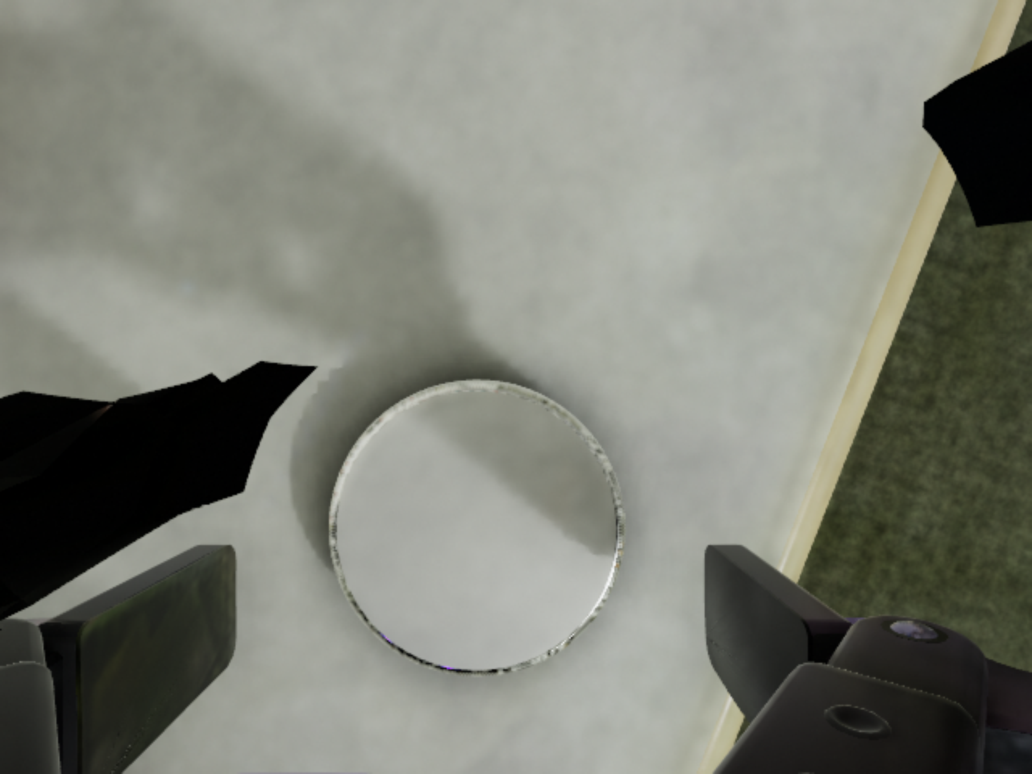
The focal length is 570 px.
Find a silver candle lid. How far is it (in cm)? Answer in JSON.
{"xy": [460, 518], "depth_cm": 12.0}
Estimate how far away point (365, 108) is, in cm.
13.2
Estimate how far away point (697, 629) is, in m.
0.133
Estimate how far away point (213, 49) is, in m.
0.132
